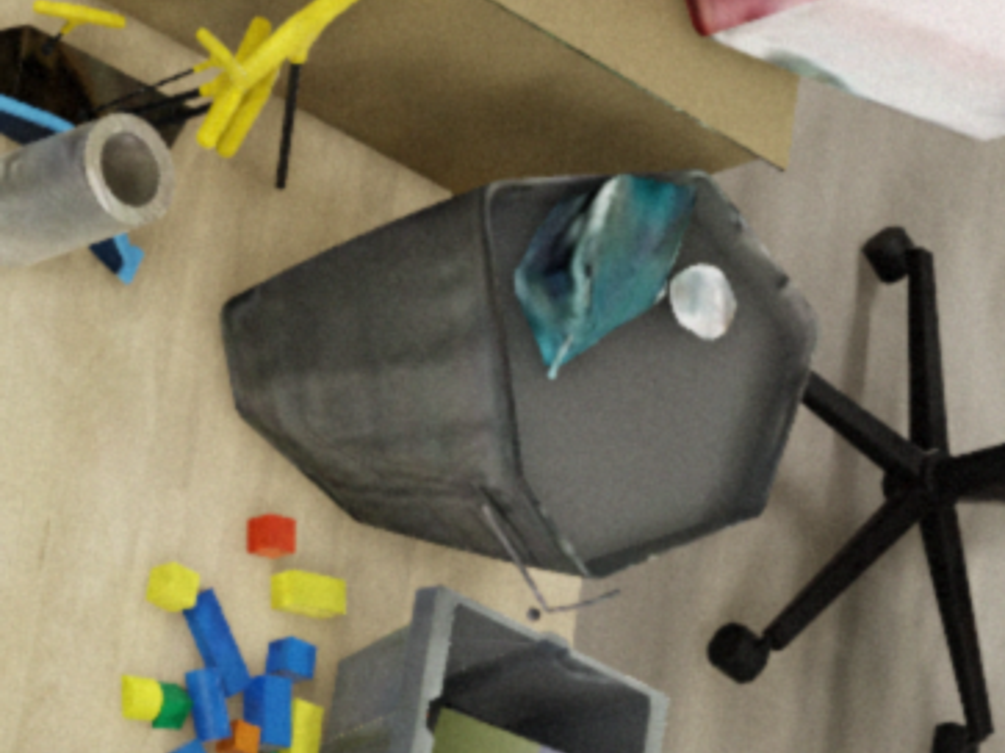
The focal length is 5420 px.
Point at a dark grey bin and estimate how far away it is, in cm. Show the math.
Pixel: (668, 388)
Edges: (325, 495), (780, 268)
Apparent span = √((780 − 325)² + (495 − 268)²) = 508 px
True span ≈ 43.6 cm
Distance = focal length × true span ÷ apparent span = 5420 × 43.6 ÷ 508 = 465.2 cm
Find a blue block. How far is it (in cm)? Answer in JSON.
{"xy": [214, 624], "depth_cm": 450.4}
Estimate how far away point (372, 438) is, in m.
4.477
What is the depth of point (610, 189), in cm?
445.4
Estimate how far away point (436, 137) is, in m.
4.720
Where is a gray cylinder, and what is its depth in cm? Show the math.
Pixel: (40, 178)
Edges: (60, 133), (96, 243)
Apparent span = √((96 − 60)² + (243 − 133)²) = 116 px
True span ≈ 9.2 cm
Distance = focal length × true span ÷ apparent span = 5420 × 9.2 ÷ 116 = 429.9 cm
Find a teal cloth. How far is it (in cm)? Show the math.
Pixel: (596, 292)
Edges: (562, 197), (644, 312)
Apparent span = √((644 − 562)² + (312 − 197)²) = 141 px
True span ≈ 12.1 cm
Distance = focal length × true span ÷ apparent span = 5420 × 12.1 ÷ 141 = 465.1 cm
